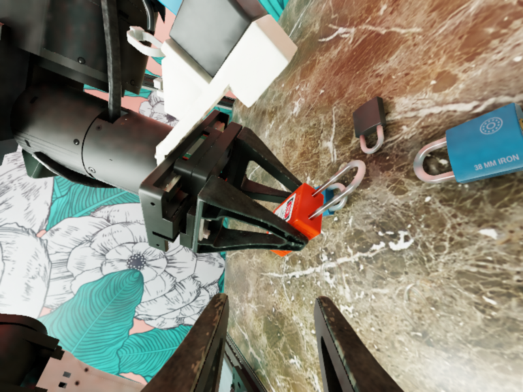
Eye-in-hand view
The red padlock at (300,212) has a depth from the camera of 15 cm.
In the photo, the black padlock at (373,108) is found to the right of the gripper.
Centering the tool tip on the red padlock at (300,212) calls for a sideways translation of 2 cm right.
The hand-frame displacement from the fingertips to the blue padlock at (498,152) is 13 cm right, 5 cm up and 6 cm forward.
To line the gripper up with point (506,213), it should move 14 cm right and 2 cm up.
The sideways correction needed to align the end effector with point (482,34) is 14 cm right.
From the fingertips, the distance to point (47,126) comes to 17 cm.
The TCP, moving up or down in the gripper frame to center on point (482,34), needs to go 11 cm up.
